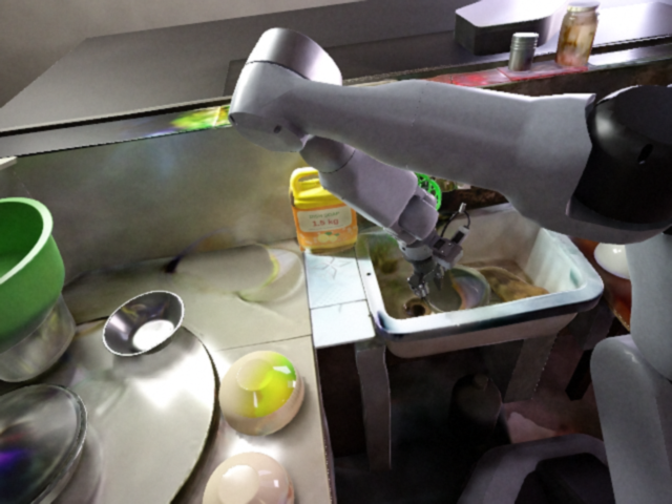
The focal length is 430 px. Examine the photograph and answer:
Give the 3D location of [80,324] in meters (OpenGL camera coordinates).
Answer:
(-0.565, -0.161, -0.940)

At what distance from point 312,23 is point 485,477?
1575 millimetres

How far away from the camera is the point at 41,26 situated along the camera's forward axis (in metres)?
1.72

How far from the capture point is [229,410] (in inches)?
28.54

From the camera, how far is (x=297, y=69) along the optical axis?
431 mm

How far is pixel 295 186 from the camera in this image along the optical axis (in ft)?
3.14

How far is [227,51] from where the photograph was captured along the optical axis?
1407mm

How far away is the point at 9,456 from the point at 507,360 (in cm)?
126.7

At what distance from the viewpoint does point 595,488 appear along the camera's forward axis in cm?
86.6

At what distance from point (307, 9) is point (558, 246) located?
1403 mm

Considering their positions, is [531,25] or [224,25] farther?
[224,25]

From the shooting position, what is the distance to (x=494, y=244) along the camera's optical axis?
119.1 cm

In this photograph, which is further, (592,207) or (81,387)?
(81,387)

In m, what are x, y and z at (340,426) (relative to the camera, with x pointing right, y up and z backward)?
(0.014, -0.510, -1.239)

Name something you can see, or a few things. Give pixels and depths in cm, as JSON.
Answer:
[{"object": "steel canister", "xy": [518, 57], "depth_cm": 96.4}, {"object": "cylindrical container", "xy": [578, 47], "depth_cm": 94.8}, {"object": "dark rounded container", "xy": [469, 416], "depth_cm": 125.4}]

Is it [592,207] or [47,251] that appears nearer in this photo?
[592,207]

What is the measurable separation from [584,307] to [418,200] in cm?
47.7

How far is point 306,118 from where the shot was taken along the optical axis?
42.0 centimetres
